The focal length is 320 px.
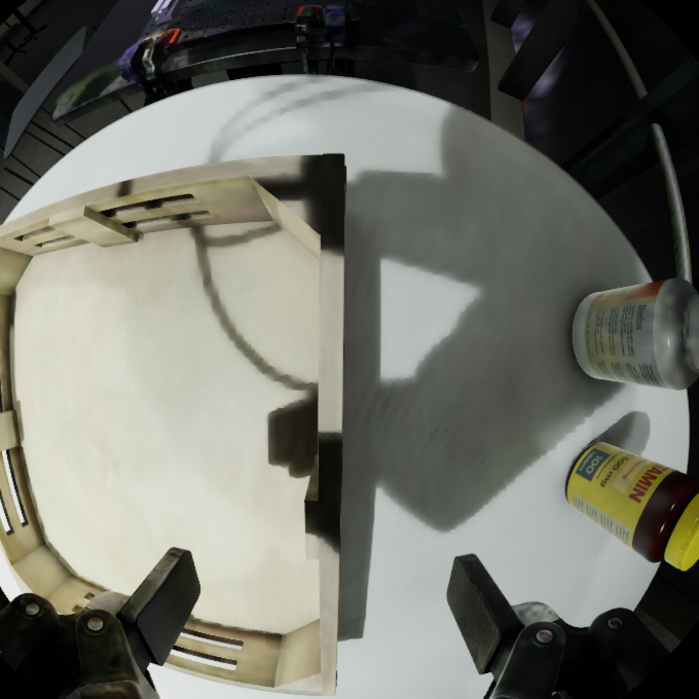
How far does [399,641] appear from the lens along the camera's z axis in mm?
172

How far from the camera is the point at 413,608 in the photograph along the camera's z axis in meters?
0.171

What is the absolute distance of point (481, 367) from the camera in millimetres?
167

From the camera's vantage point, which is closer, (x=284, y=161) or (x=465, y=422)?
(x=284, y=161)

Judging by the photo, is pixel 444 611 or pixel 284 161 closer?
pixel 284 161

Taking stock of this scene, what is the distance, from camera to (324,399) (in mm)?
110

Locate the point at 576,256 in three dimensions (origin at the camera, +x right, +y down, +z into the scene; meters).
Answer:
(0.152, -0.060, 0.168)

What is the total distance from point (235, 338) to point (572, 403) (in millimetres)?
210

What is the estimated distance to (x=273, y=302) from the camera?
0.159m

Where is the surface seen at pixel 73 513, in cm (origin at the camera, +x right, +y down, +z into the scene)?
(-21.5, 13.3, 15.7)

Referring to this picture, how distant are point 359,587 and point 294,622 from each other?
0.059 metres

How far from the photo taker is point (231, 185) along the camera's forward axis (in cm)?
11.3

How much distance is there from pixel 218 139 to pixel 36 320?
19.0 centimetres

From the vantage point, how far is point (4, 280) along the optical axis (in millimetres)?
135

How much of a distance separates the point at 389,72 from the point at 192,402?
6.316 ft

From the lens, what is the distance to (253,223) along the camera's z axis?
15.7 centimetres

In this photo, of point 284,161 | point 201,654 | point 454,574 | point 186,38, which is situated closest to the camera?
point 454,574
